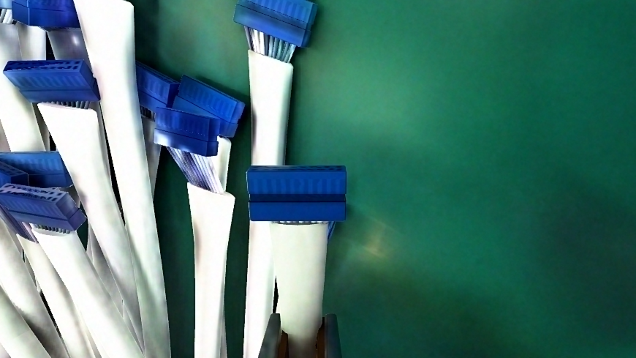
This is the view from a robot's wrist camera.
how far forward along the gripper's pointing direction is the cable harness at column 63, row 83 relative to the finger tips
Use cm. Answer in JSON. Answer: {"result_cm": 4.1}
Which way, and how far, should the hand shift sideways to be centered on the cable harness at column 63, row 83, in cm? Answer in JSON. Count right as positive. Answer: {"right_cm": -9.0}
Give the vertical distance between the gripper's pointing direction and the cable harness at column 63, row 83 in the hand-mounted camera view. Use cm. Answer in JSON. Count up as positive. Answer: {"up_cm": 8.6}
